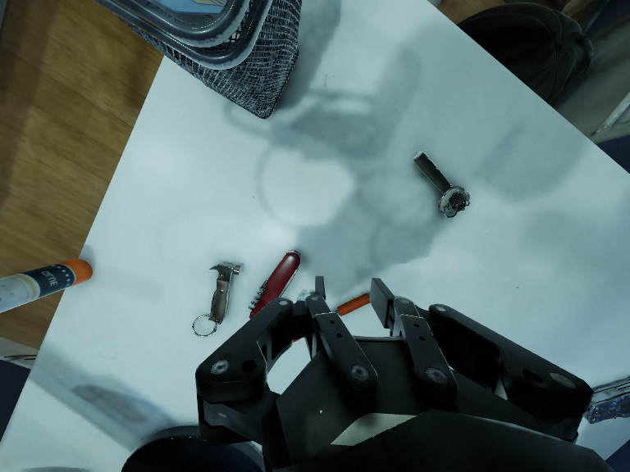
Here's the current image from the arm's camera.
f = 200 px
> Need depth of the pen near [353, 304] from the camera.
Around 21.9cm.
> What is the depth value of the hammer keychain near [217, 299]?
The depth is 21.2cm.
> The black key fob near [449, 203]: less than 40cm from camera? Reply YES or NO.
YES
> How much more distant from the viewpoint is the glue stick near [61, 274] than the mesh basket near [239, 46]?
That's about 10.6cm.
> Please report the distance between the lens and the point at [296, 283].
About 22.5cm from the camera.
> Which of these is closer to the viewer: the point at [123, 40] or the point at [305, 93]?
Looks like the point at [305, 93].
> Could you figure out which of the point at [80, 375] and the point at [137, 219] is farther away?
The point at [80, 375].
